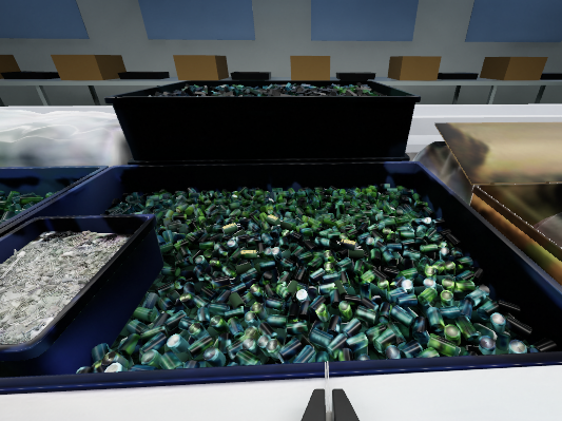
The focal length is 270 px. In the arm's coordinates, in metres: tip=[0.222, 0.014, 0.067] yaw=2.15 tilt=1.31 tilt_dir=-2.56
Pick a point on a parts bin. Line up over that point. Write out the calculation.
Parts bin: at (163, 137)
Spot straight below the gripper: (325, 409)
Error right in the picture ≈ -0.198 m
Error up in the picture ≈ 0.289 m
Picture right, in the arm's axes = (cos(yaw), sin(yaw)) = (cos(2.15), sin(2.15)) = (-0.547, 0.837)
Picture up, in the arm's axes = (-sin(yaw), cos(yaw)) = (-0.837, -0.547)
Move = error right × picture right + error up × picture up = -0.198 × (-0.547, 0.837) + 0.289 × (-0.837, -0.547) = (-0.134, -0.324) m
New position = tip + move = (0.222, 0.014) + (-0.134, -0.324) = (0.088, -0.310) m
Length of the move = √((-0.134)² + (-0.324)²) = 0.351 m
Already lined up (within 0.02 m)? 0.351 ≥ 0.02, so no
